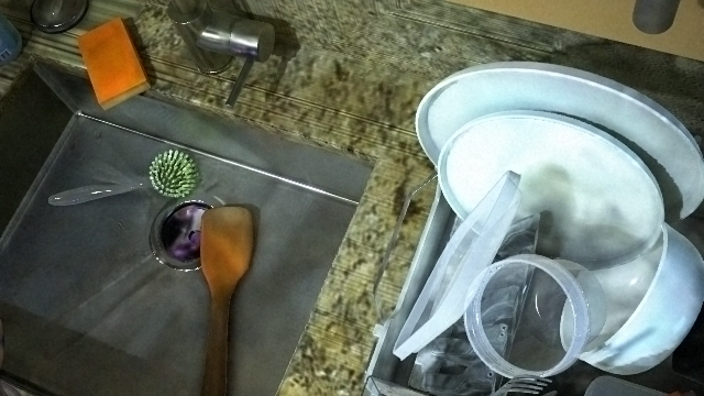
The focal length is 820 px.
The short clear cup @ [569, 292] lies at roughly 62.8 cm from the camera.
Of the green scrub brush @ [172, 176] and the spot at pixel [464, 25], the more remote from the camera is the green scrub brush @ [172, 176].
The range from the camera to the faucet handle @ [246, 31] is 96.5 cm.
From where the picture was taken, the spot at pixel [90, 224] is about 117.2 cm away.
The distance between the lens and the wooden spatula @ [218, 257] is 110.8 cm.
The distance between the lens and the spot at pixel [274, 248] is 111.2 cm.
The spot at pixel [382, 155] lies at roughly 96.6 cm from the camera.
